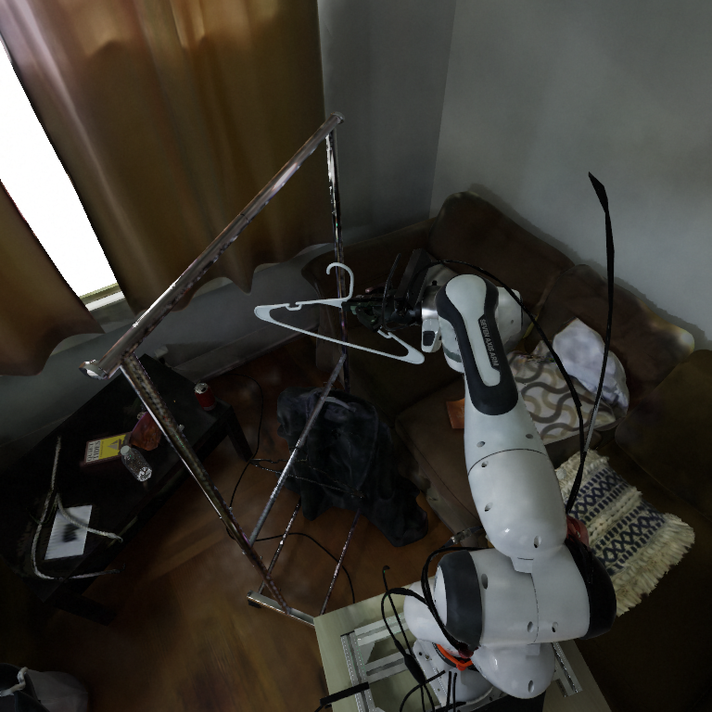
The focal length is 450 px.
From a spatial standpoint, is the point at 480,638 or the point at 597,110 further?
the point at 597,110

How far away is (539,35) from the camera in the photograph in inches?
67.58

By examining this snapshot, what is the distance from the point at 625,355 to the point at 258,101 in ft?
5.248

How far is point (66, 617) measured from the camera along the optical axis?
182.5cm

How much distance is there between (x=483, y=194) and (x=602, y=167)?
2.175 feet

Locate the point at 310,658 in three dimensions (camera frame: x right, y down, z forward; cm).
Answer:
(-17.6, 115.9, 172.5)

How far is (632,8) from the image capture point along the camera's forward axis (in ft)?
4.680

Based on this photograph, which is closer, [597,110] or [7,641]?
[597,110]

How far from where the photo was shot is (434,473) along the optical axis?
175.9 cm

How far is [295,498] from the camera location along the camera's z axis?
7.025ft

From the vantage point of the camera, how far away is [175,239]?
5.874 ft

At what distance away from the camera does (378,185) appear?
2.398m

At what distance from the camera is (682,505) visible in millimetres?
1610

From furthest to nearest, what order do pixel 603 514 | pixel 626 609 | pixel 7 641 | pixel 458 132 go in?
pixel 458 132
pixel 7 641
pixel 603 514
pixel 626 609

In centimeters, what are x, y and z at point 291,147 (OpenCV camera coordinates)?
(-25.7, -83.1, 179.9)

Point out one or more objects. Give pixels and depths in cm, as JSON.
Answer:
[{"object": "white paper card", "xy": [67, 541], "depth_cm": 158.2}, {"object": "clear water bottle", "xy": [134, 467], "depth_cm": 164.2}, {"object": "white clothes hanger", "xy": [410, 358], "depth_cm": 103.1}, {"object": "white rope", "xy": [34, 517], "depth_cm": 163.0}, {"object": "metal clothes rack", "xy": [162, 415], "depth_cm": 67.7}]

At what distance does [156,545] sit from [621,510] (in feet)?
6.113

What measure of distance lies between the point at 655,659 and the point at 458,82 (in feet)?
7.788
